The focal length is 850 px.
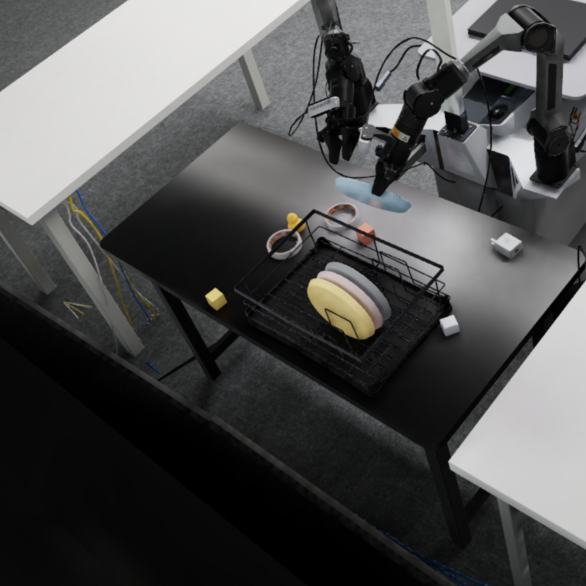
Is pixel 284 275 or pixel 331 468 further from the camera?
pixel 331 468

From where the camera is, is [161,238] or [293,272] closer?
[293,272]

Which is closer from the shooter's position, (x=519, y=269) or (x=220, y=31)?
(x=519, y=269)

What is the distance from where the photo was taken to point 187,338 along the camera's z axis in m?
2.70

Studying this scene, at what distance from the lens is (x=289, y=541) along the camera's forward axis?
2.40m

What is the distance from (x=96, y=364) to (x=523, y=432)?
1863 millimetres

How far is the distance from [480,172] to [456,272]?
1.181 feet

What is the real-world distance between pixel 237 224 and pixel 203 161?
1.089ft

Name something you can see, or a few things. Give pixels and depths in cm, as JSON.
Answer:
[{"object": "black dish rack", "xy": [392, 341], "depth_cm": 189.6}, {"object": "yellow plate", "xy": [323, 291], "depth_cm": 182.1}, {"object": "light blue plate", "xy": [362, 195], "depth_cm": 187.8}]

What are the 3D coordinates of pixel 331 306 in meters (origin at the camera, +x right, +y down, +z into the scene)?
(0.084, 0.030, 1.856)

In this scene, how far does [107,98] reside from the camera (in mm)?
2777

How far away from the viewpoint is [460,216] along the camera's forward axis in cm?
211.0

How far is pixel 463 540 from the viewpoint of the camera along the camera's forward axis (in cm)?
221.3

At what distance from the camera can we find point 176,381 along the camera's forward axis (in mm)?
2902

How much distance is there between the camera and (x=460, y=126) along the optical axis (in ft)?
6.97

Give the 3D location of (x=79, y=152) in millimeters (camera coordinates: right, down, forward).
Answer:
(-655, -431, 2610)

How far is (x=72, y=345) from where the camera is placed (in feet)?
10.34

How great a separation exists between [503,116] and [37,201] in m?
1.34
